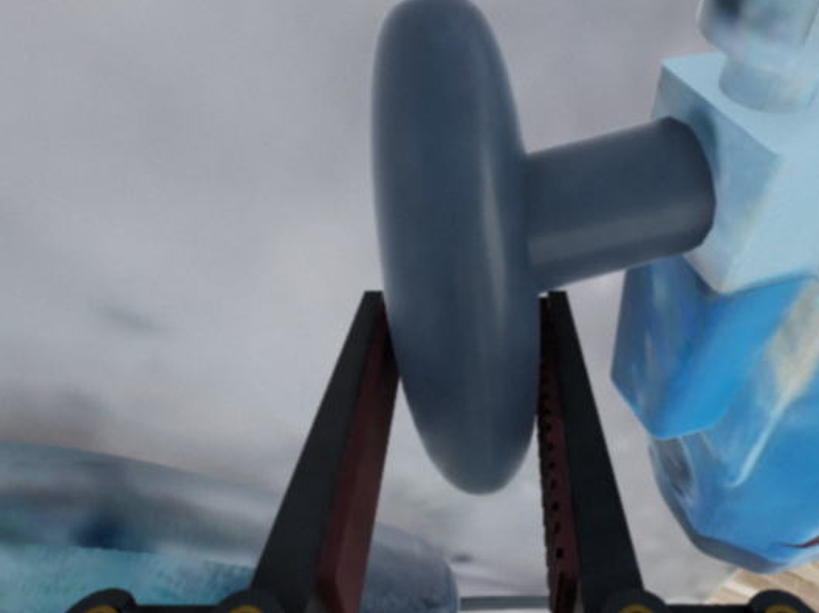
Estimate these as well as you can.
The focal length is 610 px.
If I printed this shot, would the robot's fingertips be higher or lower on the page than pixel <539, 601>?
higher
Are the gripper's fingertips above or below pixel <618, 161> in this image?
below
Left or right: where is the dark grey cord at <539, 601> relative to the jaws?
right
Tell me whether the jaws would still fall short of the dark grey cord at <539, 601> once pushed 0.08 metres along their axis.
no
